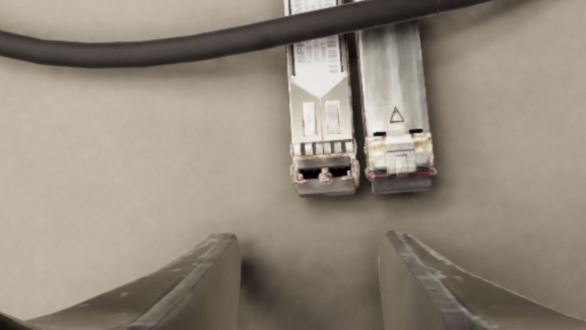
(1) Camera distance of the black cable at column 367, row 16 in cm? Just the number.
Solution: 13.6
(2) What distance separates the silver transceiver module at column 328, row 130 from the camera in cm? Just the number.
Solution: 14.1
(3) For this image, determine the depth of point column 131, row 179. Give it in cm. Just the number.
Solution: 15.3
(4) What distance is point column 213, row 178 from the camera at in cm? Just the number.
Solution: 15.2
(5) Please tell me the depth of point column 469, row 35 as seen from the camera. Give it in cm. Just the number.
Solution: 15.2
